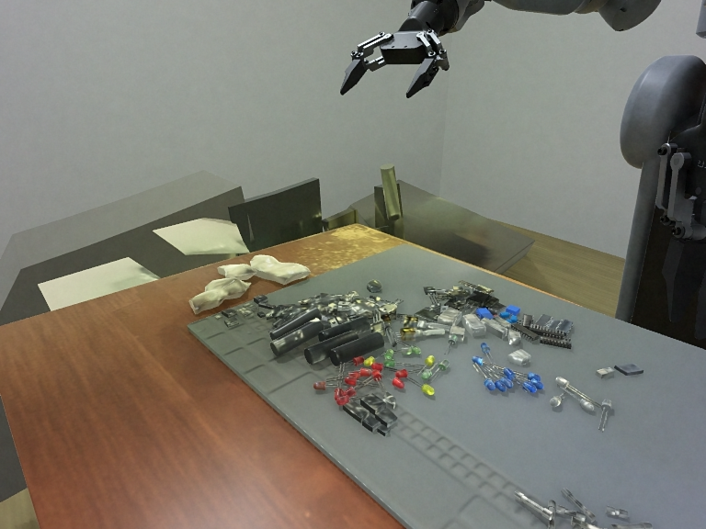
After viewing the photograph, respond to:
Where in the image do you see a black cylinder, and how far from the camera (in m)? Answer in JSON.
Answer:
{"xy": [358, 347], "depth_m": 0.350}

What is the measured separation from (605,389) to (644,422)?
1.32 inches

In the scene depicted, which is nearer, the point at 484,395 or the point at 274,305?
the point at 484,395

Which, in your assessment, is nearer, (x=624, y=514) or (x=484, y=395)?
(x=624, y=514)

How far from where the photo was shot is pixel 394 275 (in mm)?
503

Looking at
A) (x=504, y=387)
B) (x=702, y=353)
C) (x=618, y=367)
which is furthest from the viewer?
(x=702, y=353)

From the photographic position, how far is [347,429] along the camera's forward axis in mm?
286

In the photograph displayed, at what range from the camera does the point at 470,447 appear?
27.2 centimetres

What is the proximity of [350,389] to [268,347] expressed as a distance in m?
0.092

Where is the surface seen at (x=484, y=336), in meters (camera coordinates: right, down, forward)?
(0.115, 0.063, 0.386)

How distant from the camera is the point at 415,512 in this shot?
23.2cm

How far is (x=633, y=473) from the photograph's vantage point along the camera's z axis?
0.835 ft

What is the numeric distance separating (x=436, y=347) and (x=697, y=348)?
0.218 m

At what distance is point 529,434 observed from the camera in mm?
282

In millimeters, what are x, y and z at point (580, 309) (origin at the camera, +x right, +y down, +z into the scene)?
(221, 44, 430)

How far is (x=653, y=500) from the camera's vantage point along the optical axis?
23.8cm

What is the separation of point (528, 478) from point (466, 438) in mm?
41

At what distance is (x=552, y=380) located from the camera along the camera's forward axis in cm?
33.1
